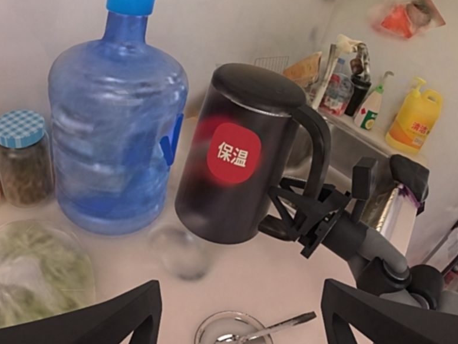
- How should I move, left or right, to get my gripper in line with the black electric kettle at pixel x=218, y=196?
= left
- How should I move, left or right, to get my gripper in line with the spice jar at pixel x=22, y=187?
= left
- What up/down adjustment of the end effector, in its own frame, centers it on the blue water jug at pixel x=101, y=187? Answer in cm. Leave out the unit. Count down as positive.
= 3.4
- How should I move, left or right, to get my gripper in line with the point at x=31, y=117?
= left
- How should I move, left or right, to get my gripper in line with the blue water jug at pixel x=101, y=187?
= left
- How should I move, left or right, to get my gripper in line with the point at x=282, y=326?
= right
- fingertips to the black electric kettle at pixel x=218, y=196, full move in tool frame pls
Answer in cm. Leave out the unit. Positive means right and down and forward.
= [-2.4, 6.2, 29.9]
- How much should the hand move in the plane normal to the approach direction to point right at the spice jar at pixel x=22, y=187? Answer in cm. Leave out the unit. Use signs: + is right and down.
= [-30.7, 4.6]
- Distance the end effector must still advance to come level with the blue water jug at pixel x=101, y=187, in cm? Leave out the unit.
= 23.8
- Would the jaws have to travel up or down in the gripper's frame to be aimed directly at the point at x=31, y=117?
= up
